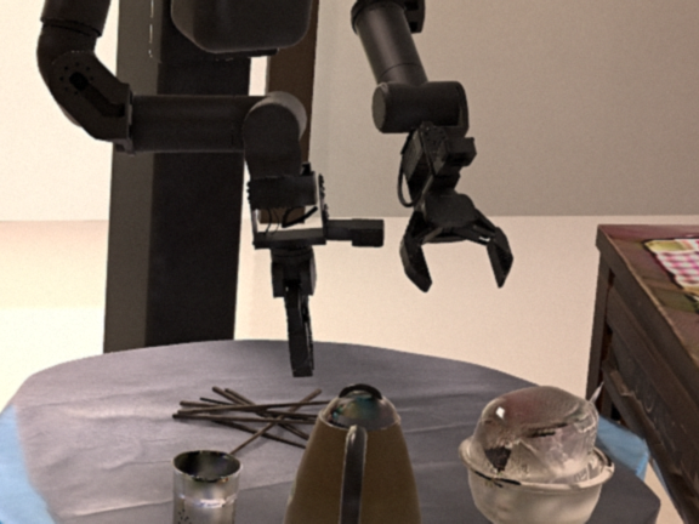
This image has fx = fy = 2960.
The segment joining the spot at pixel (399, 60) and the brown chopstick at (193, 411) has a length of 67 cm.
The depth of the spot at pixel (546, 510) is 366 cm.
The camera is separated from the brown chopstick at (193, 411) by 396 cm.
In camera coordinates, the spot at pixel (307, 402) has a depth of 398 cm.
